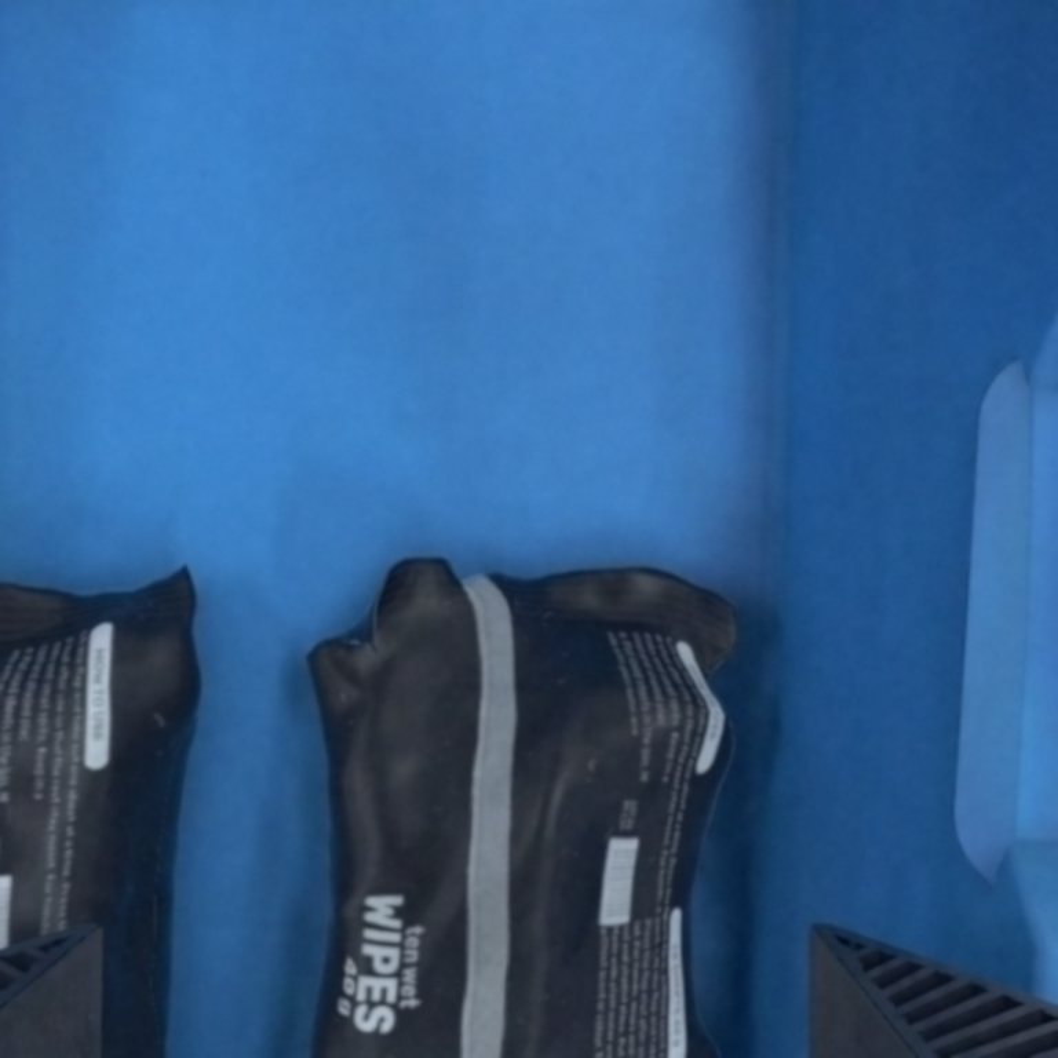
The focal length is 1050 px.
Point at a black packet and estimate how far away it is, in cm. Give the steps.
Position in the image: (502, 885)
Endpoints: (327, 807), (714, 807)
Span in the image = 714 − 327 = 387 px
Real span ≈ 7.0 cm
Depth = focal length × real span / span in the image = 1050 × 7.0 / 387 = 19.0 cm
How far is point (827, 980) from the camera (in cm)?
12.1
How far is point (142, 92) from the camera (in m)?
0.208
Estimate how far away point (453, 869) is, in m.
0.177
